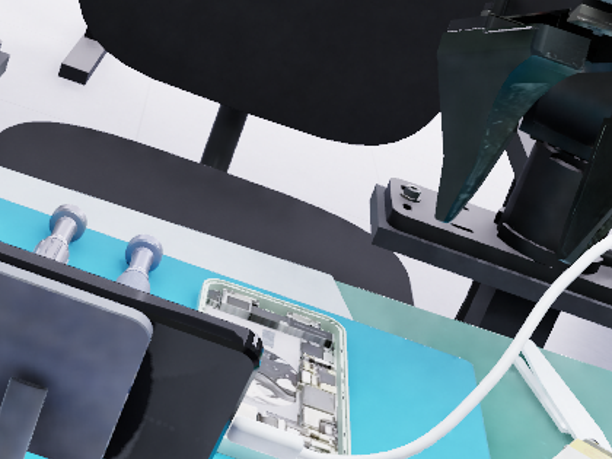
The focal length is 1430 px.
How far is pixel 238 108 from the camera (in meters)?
1.612

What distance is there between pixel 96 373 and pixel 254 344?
4.9 centimetres

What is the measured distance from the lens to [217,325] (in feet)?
1.352

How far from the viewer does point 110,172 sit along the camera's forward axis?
1.534 m

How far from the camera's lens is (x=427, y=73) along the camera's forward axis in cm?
161.1

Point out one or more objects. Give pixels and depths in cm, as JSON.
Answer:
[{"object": "grey screwdriver", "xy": [72, 230], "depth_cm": 65.3}, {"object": "white cable", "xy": [484, 385], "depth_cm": 45.7}]

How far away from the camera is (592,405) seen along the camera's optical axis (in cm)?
72.6

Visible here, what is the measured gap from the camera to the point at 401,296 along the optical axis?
4.955 feet

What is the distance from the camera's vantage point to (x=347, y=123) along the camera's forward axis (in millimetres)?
1619

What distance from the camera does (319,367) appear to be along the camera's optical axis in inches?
24.92

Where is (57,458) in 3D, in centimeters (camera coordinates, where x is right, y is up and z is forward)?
(-8.0, -7.4, 45.7)

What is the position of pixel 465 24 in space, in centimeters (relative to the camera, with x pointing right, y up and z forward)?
(6.7, 8.7, 61.9)
